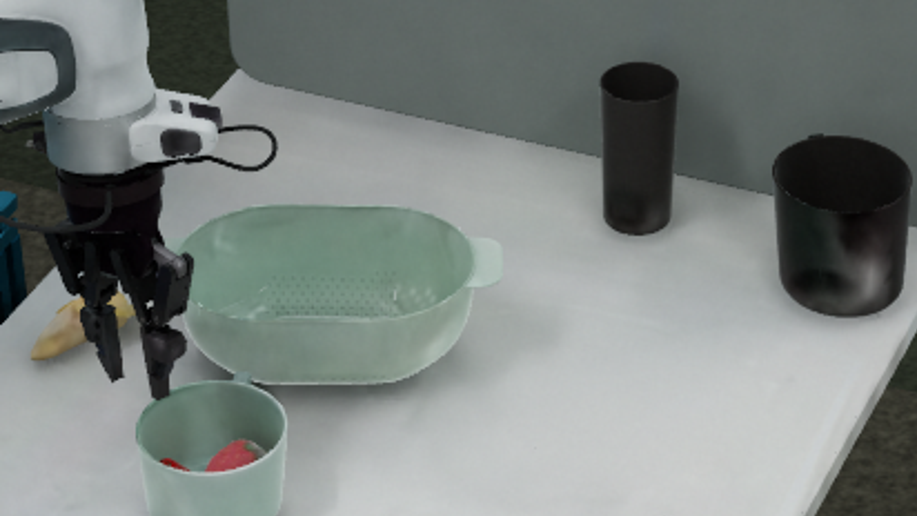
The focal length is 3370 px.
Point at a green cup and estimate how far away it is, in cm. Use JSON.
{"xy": [214, 425], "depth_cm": 281.4}
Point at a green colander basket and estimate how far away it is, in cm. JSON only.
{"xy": [383, 301], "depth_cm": 301.3}
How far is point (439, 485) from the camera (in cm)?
282.4
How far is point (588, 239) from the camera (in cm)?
312.3
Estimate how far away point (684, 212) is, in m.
3.162
